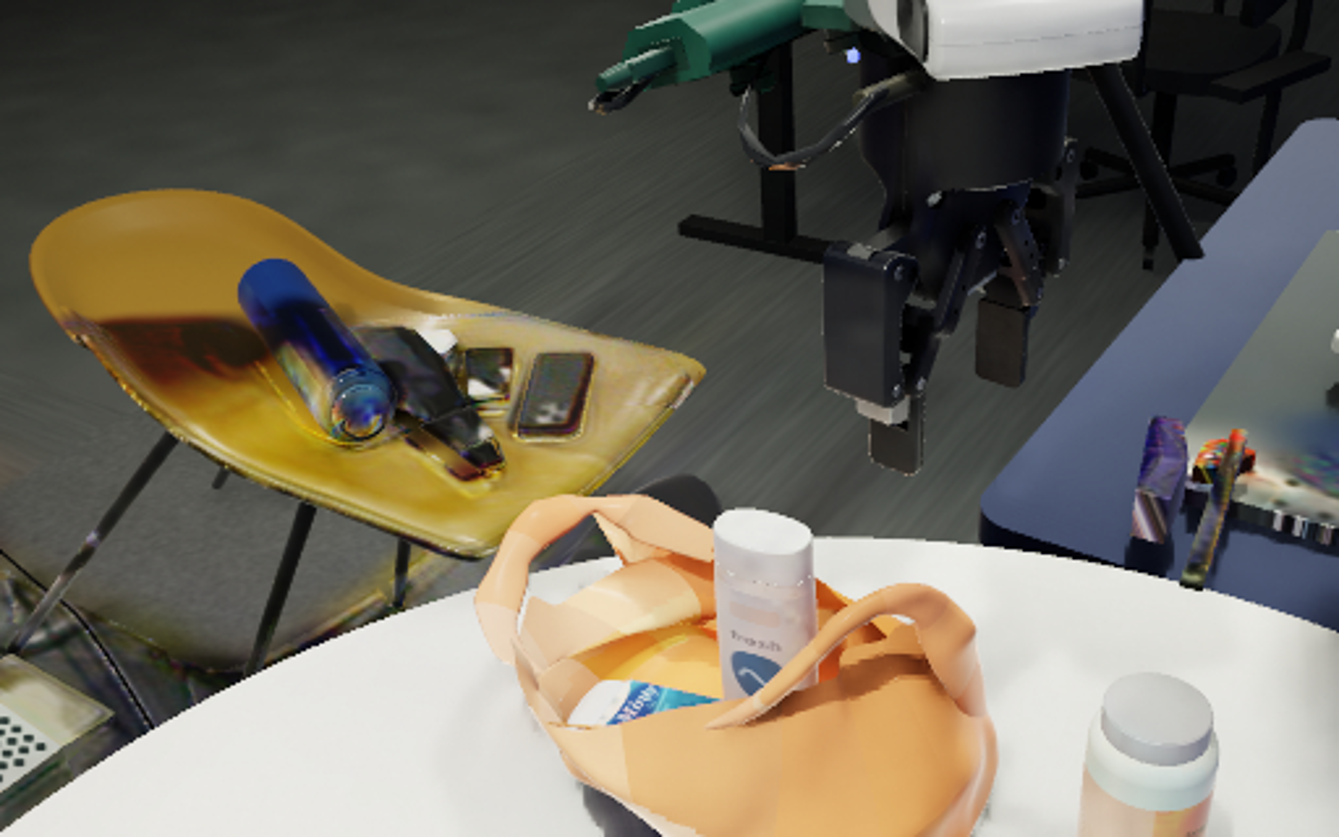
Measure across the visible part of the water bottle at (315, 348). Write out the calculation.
True size ~ 8.5 cm
Endpoints: (283, 371), (347, 328)
Size in the image = sqrt((347 - 283)**2 + (371 - 328)**2) = 77 px
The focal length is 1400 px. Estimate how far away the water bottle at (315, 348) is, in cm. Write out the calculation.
Depth = focal length * true size / size in the image = 1400 * 8.5 / 77 = 154.5 cm
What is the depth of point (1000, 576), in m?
0.788
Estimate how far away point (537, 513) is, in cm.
72.0
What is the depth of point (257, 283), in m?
1.715
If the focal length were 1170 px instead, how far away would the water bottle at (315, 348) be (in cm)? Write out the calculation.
Depth = focal length * true size / size in the image = 1170 * 8.5 / 77 = 129.2 cm
